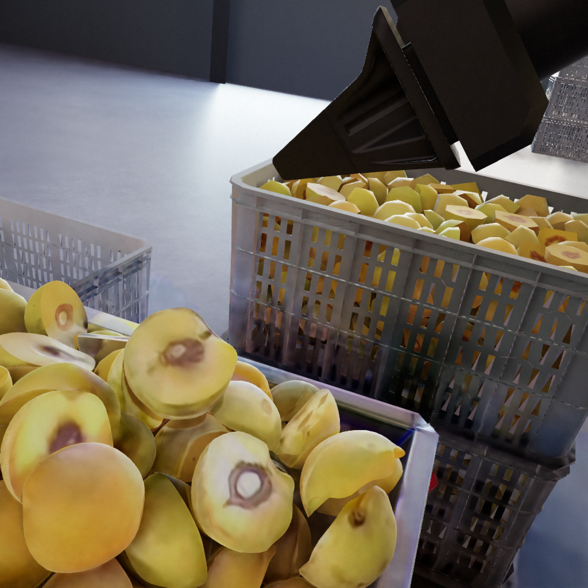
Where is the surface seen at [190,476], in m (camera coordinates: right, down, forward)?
(-0.065, 0.114, 0.341)

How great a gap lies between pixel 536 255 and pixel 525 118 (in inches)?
22.65

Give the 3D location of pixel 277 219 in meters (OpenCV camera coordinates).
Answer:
(-0.023, -0.102, 0.743)

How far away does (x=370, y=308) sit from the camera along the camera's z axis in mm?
732

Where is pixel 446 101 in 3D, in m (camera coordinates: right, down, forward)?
(0.047, -0.059, 0.167)

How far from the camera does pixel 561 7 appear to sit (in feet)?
0.668

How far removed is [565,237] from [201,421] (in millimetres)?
603

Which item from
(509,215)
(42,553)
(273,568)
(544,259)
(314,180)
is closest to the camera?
(42,553)

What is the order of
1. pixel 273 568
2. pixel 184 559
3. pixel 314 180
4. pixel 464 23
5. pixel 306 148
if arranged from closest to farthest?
1. pixel 464 23
2. pixel 306 148
3. pixel 184 559
4. pixel 273 568
5. pixel 314 180

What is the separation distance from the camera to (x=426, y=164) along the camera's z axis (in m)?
0.201

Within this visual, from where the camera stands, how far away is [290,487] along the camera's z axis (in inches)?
13.18

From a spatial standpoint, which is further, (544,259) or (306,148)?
(544,259)

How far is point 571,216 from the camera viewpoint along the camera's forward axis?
2.684ft

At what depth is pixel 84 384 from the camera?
0.310 m

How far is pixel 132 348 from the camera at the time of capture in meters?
0.337

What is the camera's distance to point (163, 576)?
0.287 m

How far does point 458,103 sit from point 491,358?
56.5 centimetres

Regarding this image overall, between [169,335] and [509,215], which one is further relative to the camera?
[509,215]

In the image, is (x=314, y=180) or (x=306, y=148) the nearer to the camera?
(x=306, y=148)

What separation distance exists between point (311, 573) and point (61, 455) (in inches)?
6.04

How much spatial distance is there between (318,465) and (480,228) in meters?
0.505

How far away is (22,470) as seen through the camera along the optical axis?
0.866 feet
